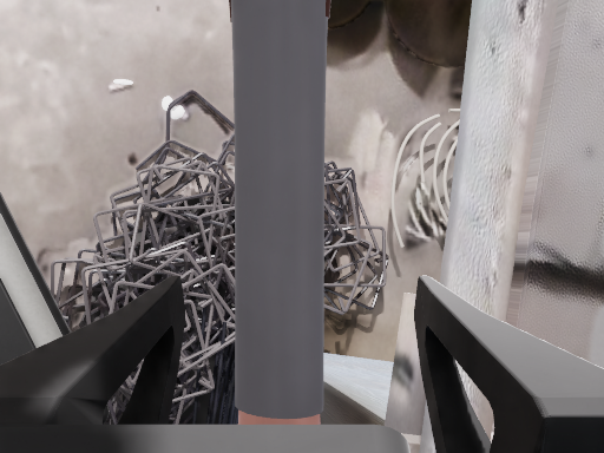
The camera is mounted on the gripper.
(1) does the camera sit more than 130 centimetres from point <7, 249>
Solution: no
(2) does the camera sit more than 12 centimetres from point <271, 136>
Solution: yes
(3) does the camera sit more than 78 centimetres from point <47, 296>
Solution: yes
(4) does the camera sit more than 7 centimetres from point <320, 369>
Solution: yes
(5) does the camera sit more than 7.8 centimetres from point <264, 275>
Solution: yes
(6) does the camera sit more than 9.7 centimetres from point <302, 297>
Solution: yes
